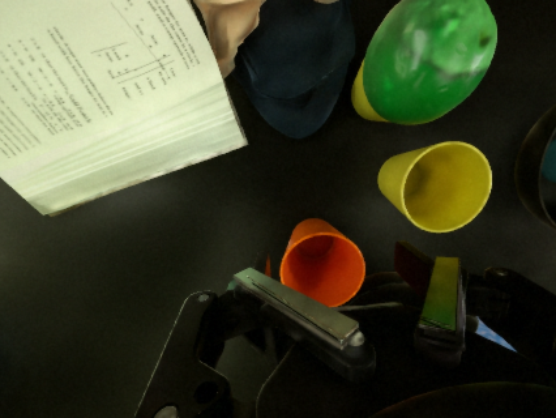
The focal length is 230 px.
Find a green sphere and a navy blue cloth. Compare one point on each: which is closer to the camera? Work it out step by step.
Green sphere: at (445, 55), depth ≈ 12.9 cm
Navy blue cloth: at (307, 77), depth ≈ 22.4 cm
Compare the depths: 12.9 < 22.4
Closer: green sphere
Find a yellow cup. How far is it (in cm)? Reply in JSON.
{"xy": [441, 187], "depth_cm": 24.4}
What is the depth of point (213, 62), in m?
0.202
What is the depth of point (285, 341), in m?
0.092
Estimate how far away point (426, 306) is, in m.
0.076
